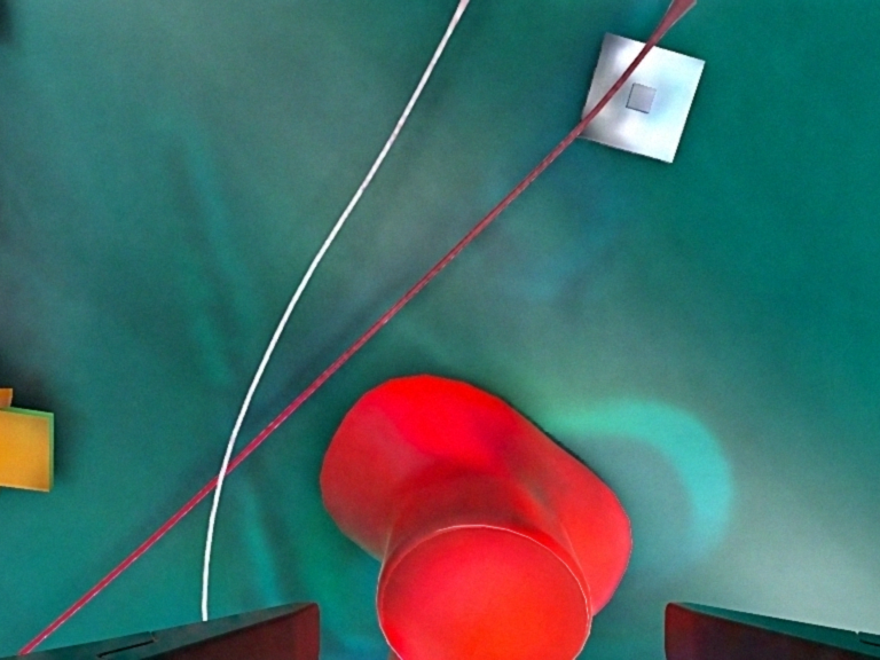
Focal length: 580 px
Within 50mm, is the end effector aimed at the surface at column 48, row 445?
No
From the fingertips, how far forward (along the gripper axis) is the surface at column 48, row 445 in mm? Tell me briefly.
About 34mm.
